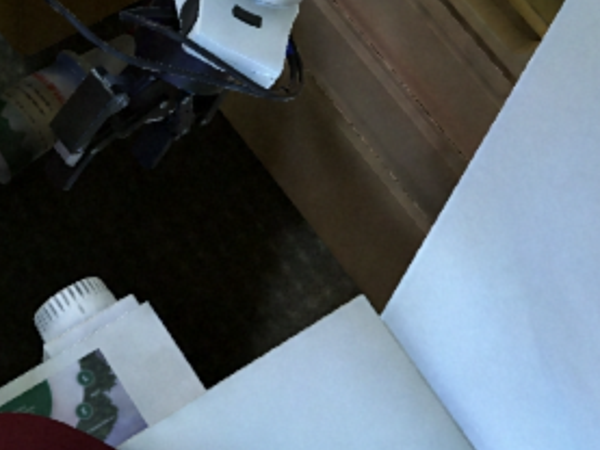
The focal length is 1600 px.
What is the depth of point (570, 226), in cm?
73.9
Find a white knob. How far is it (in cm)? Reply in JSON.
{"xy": [83, 306], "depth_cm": 119.5}
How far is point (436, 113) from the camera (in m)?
1.361
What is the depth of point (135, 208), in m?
1.877
